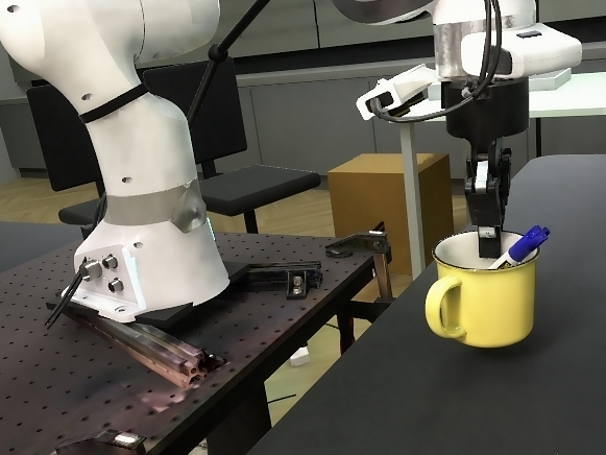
When point (171, 263) and the yellow mug located at (492, 322) are compared by distance to the camera, the closer is the yellow mug located at (492, 322).
When point (452, 350) and point (229, 210) are compared by distance to the camera, the closer is point (452, 350).
When point (213, 442) and point (535, 369) are compared by distance to the camera, the closer is point (535, 369).
When point (505, 426) and point (108, 263) are compared by distance to the camera, the closer is point (505, 426).
Measured point to point, point (213, 442) and the yellow mug located at (492, 322) are 38.0 centimeters apart.
The actual distance between point (171, 263) and point (505, 426) is close to 40.3 centimeters.
The Euclidean distance from point (229, 210) to point (452, 350) measures 184.6 centimeters.
